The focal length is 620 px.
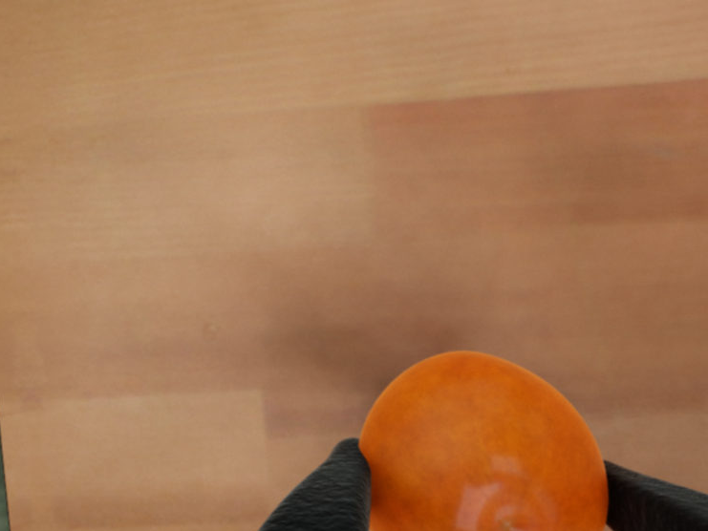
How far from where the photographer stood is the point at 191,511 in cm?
20.5

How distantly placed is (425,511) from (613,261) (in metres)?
0.12

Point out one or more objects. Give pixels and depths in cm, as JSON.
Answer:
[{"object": "tangerine", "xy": [517, 500], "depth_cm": 12.2}]

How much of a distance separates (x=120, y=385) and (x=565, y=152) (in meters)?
0.16

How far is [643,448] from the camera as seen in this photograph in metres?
0.21

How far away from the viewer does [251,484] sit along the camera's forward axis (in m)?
0.20

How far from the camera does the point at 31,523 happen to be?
204mm

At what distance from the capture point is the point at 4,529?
670mm

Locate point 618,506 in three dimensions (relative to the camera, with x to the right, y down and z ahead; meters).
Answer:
(0.053, 0.049, 0.132)

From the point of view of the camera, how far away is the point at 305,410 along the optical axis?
20.4 centimetres

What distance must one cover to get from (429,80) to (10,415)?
17.7cm

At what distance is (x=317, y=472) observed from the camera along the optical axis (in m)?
0.13

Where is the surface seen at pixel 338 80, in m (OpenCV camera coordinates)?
(-0.005, -0.059, 0.198)

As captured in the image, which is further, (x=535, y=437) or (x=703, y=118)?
(x=703, y=118)

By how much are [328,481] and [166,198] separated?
0.380ft

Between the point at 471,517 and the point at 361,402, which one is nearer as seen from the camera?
the point at 471,517

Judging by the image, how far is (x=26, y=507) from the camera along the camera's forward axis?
0.668ft
